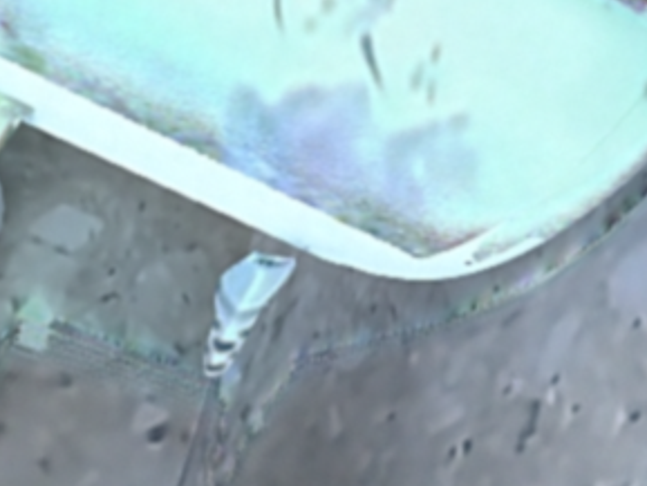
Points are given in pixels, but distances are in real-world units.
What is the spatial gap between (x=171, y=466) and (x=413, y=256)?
191mm

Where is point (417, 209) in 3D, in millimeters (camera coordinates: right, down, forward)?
(27, -10, 396)

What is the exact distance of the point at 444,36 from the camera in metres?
0.346

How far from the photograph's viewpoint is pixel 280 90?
35.4 centimetres

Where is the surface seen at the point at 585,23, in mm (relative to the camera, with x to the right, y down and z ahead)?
(67, -56, 354)

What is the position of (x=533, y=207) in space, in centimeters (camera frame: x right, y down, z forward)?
(6.0, -1.0, 39.6)

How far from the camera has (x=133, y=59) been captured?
34.6cm

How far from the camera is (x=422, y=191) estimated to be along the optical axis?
1.274ft

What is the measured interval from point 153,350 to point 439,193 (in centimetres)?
21.3

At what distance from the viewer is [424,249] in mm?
417

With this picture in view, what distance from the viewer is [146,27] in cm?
33.7

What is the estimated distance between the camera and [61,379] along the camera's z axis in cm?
54.6

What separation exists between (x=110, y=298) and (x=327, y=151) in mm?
207

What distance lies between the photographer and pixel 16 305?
1.761ft

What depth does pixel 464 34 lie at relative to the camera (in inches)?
13.66

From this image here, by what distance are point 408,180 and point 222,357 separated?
3.96 inches

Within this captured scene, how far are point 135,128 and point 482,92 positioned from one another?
9.3 cm
